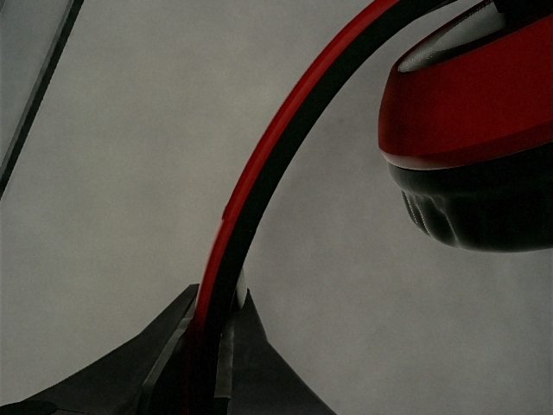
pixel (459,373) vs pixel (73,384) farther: pixel (459,373)
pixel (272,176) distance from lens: 0.120 metres
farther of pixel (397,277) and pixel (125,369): pixel (397,277)
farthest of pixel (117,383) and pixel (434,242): pixel (434,242)
